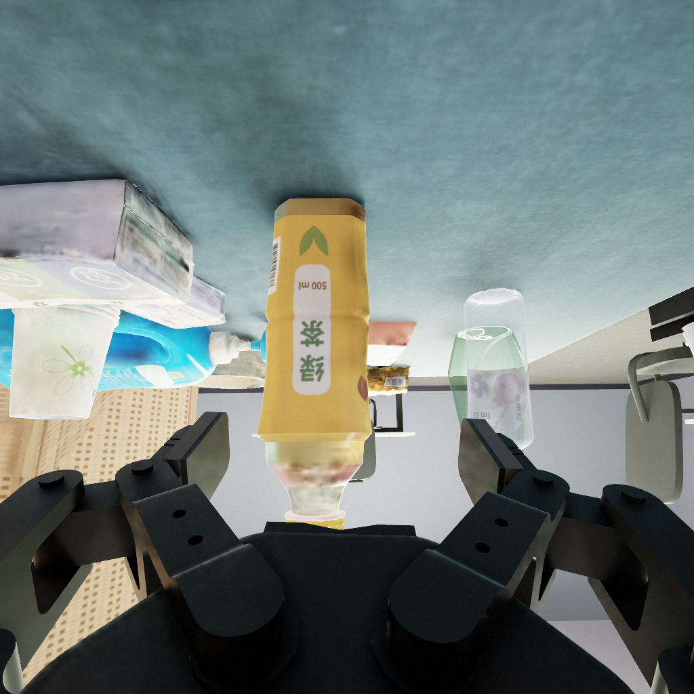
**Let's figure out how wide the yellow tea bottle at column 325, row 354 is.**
Around 0.055 metres

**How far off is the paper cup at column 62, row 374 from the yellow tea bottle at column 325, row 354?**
Around 0.228 metres

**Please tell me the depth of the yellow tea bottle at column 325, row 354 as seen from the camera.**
Around 0.219 metres

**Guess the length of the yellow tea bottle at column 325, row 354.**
Around 0.179 metres

